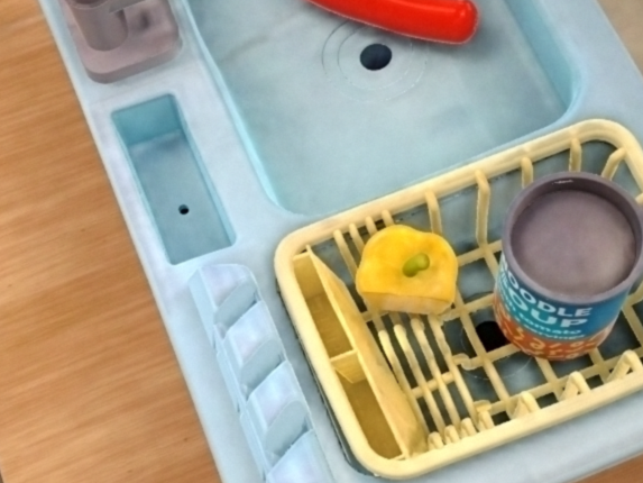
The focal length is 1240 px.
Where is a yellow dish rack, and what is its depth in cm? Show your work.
Location: (342, 346)
Edges: (456, 169), (554, 424)
Size in the image = √((554 − 456)² + (424 − 169)²) = 273 px
True size ≈ 13.2 cm
Depth = focal length × true size / size in the image = 1240 × 13.2 / 273 = 60.0 cm
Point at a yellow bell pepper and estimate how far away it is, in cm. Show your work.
Location: (401, 269)
Edges: (360, 263), (456, 275)
Size in the image = √((456 − 360)² + (275 − 263)²) = 97 px
True size ≈ 4.5 cm
Depth = focal length × true size / size in the image = 1240 × 4.5 / 97 = 57.5 cm
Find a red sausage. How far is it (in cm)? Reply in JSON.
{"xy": [452, 14], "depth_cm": 67.1}
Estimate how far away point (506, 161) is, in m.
0.597
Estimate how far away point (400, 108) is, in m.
0.685
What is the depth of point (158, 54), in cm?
63.1
